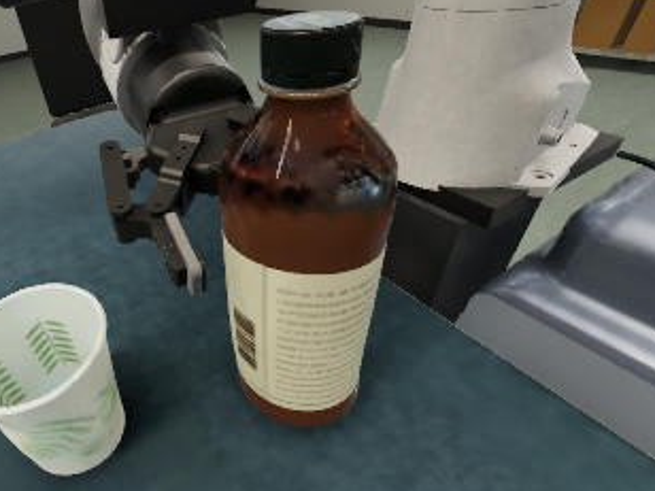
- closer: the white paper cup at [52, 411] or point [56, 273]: The white paper cup at [52, 411].
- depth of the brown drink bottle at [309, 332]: 6.6 in.
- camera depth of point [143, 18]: 7.7 in.
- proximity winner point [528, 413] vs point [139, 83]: Point [139, 83].
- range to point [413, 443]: 9.1 in.
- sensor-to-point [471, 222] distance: 16.0 in.
